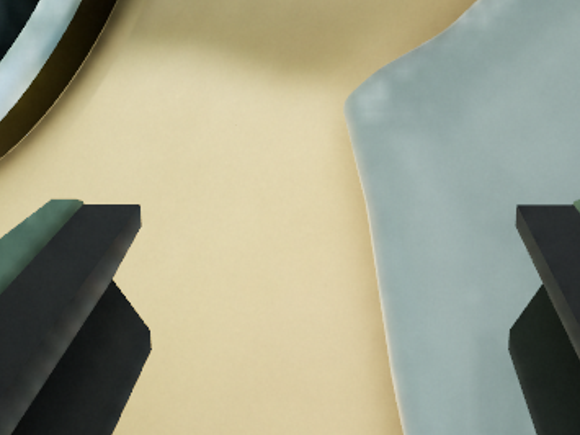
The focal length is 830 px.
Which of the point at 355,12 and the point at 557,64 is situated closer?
the point at 557,64

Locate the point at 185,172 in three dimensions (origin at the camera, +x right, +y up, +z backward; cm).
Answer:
(-3.8, 1.7, -31.0)

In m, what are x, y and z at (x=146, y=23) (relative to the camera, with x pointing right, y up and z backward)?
(-0.062, 0.084, -0.358)

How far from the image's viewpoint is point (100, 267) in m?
0.094

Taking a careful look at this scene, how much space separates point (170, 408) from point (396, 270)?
4.16 inches

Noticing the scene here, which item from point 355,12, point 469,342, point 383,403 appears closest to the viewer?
point 469,342

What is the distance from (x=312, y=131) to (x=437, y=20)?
0.179 ft

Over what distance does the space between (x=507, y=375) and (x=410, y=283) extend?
0.035 m

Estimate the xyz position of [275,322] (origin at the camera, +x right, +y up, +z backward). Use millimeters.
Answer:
(-4, -32, -259)

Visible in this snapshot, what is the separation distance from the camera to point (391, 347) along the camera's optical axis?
213mm

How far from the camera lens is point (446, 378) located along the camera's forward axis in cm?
19.4

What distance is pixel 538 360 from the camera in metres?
0.101

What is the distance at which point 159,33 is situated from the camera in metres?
0.349

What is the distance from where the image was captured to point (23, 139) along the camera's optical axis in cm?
39.8

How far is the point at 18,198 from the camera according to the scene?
0.384 meters

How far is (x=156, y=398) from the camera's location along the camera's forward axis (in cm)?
28.6

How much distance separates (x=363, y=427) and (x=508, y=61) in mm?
105

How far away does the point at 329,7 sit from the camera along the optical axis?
11.17 inches

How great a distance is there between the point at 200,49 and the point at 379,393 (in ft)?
0.532

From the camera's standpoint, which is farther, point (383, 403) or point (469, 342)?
point (383, 403)

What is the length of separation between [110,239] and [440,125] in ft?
0.436

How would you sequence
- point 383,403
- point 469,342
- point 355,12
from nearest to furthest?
point 469,342
point 383,403
point 355,12
